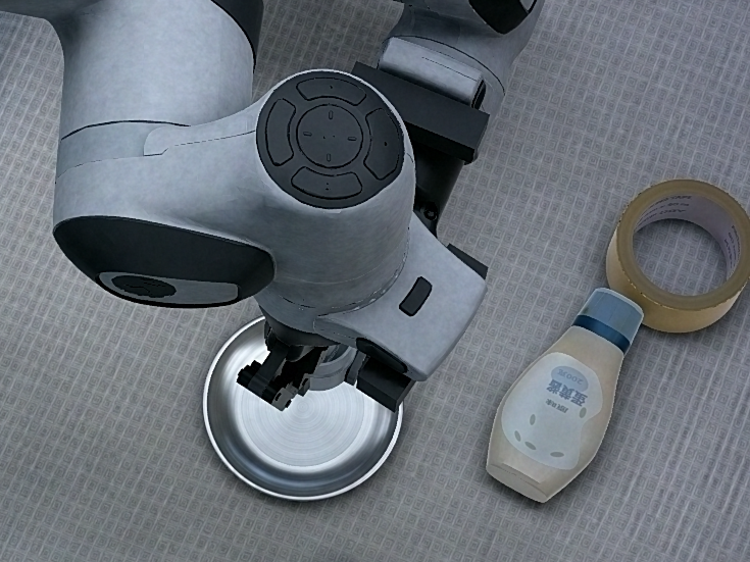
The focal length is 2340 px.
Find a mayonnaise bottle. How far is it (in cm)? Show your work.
Position in the image: (539, 432)
Edges: (516, 491), (601, 322)
Apparent size = √((601 - 516)² + (491 - 322)²) = 189 px
Actual size ≈ 12.9 cm
Distance from the camera = focal length × actual size / apparent size = 2340 × 12.9 / 189 = 159.7 cm
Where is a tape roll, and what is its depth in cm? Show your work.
Position in the image: (723, 221)
Edges: (678, 178), (678, 332)
Apparent size = 332 - 178 = 154 px
Actual size ≈ 10.7 cm
Distance from the camera = focal length × actual size / apparent size = 2340 × 10.7 / 154 = 162.6 cm
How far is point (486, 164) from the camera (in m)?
1.68
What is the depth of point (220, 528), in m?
1.61
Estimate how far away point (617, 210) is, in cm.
166.6
